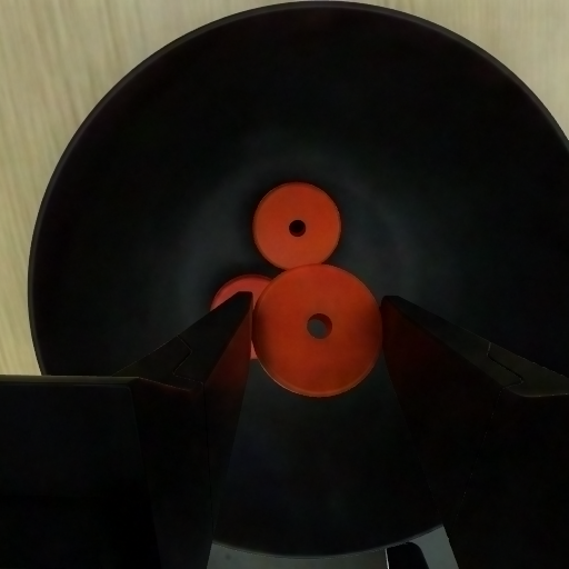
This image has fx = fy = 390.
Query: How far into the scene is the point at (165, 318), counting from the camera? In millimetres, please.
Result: 171 millimeters
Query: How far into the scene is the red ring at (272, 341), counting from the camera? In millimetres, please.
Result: 106 millimeters
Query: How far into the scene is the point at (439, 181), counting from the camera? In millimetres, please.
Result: 156 millimeters
